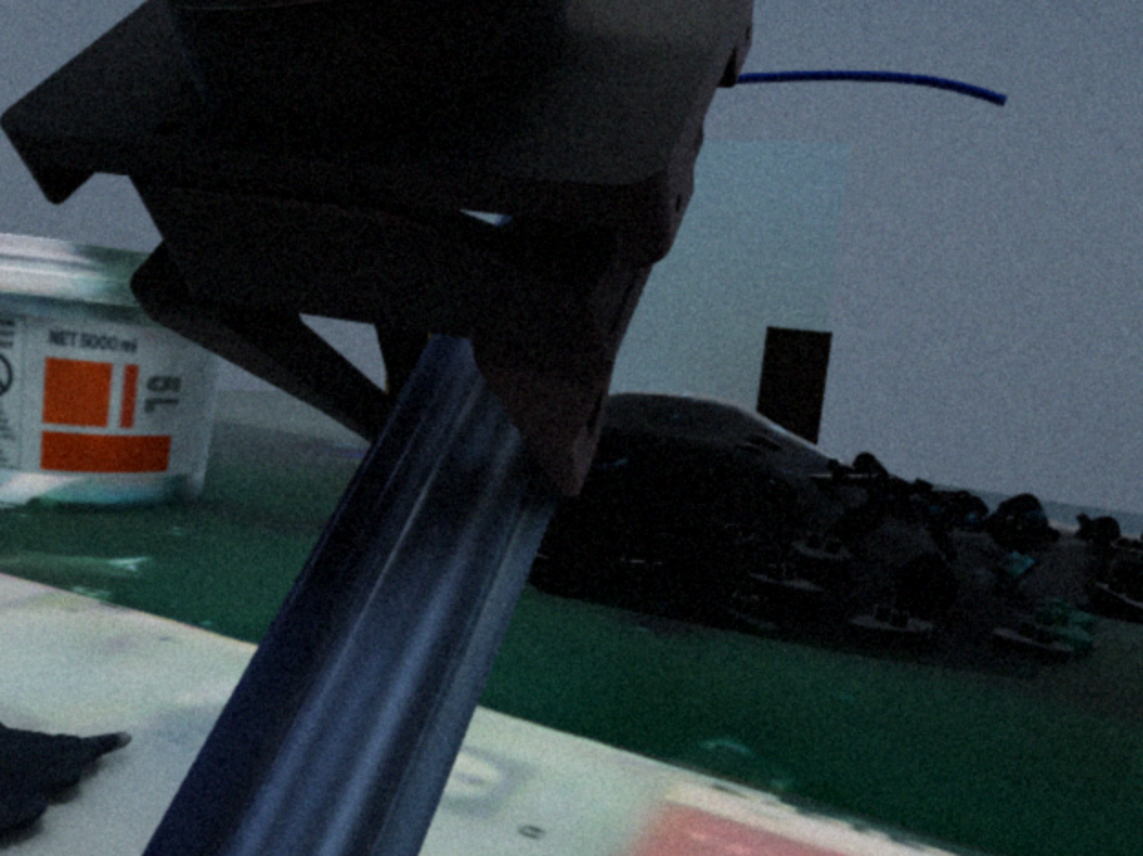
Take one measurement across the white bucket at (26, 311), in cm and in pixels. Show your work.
Actual size ≈ 20.1 cm
Edge pixels: (54, 508), (87, 244)
Apparent size = √((87 − 54)² + (508 − 244)²) = 266 px
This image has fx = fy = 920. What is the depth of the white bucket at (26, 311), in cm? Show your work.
Distance = focal length × actual size / apparent size = 920 × 20.1 / 266 = 69.5 cm
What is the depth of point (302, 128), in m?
0.120
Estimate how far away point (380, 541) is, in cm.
17.3
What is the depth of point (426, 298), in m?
0.131
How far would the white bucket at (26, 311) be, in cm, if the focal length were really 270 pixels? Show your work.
Distance = focal length × actual size / apparent size = 270 × 20.1 / 266 = 20.4 cm
